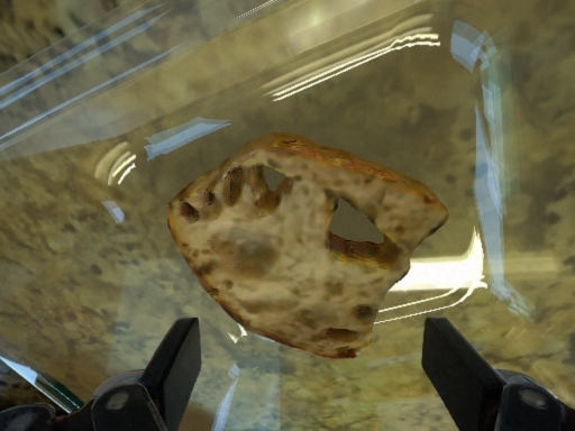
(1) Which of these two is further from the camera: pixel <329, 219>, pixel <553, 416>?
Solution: Pixel <329, 219>.
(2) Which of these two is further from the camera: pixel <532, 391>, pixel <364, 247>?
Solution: Pixel <364, 247>.
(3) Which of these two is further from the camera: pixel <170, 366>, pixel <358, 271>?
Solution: Pixel <358, 271>.
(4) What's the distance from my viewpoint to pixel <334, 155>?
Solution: 101 millimetres.
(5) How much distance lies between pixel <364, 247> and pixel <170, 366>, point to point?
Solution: 75 millimetres.
